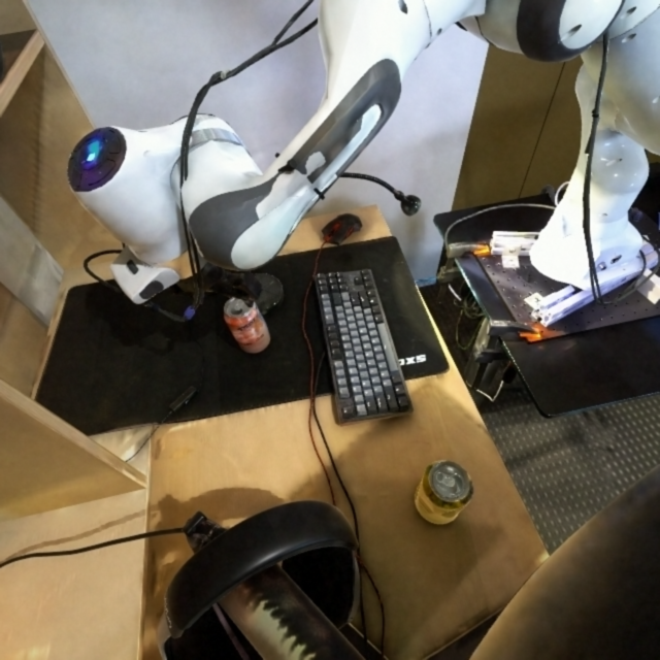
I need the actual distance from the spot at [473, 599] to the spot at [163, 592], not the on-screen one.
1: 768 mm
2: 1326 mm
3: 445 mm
3
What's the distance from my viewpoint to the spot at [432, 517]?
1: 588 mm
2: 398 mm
1
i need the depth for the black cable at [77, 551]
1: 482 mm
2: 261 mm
1
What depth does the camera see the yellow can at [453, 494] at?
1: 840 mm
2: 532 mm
2
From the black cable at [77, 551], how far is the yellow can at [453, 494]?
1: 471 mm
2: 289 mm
1
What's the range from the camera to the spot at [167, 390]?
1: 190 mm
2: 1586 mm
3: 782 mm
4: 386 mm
3
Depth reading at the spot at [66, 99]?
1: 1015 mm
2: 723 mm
2
